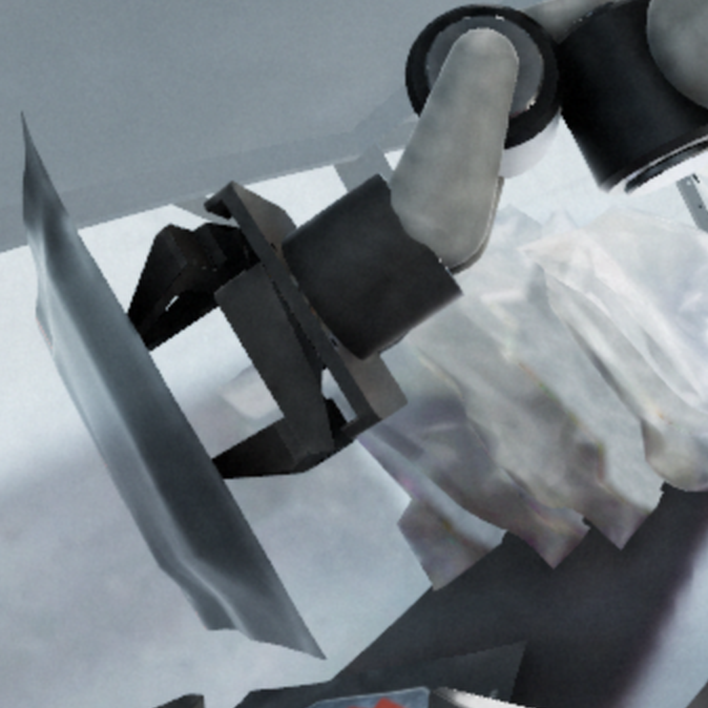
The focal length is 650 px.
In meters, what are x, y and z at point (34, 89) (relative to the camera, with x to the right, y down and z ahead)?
(-0.146, -0.123, 0.260)

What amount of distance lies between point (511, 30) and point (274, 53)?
19.5cm

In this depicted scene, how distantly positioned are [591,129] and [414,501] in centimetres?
36.5

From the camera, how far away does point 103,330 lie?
0.669 ft

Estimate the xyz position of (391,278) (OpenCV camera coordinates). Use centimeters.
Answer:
(1.3, -2.5, 22.1)

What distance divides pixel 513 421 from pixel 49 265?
1.040 ft

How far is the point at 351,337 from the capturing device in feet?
0.755

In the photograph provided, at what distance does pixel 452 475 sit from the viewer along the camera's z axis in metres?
0.435

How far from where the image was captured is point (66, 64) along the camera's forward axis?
0.838ft

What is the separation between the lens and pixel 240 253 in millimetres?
270

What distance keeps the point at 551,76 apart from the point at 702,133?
0.056 metres

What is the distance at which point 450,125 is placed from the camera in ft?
0.662

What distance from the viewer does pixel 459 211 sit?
0.691 ft

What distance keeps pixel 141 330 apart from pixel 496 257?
13.37 inches

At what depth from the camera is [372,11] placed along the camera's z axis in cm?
36.4

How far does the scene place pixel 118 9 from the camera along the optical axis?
23.9 centimetres

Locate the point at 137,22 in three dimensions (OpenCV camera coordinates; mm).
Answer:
(-95, -149, 256)
